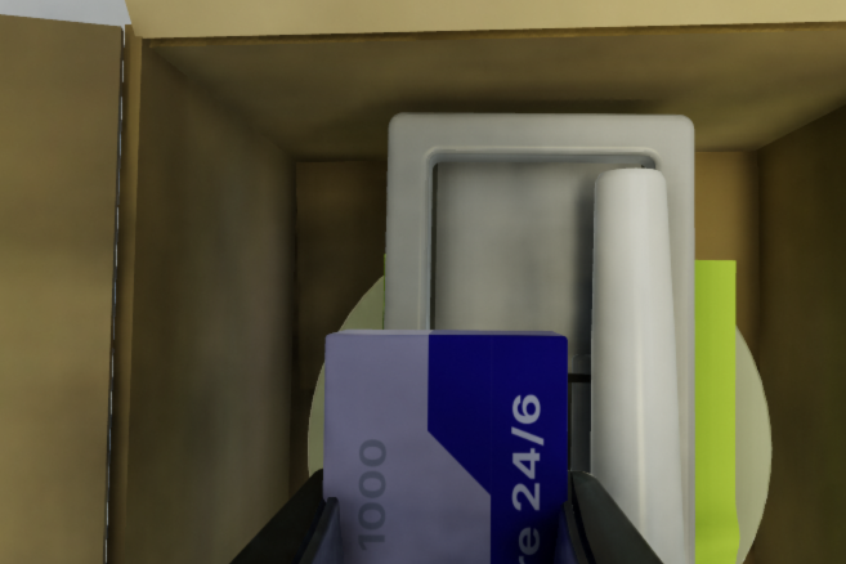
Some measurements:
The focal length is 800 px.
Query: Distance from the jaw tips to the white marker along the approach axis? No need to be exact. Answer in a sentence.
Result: The forward distance from the fingertips along the tool axis to the white marker is 3 cm.
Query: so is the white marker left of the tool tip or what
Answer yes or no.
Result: no
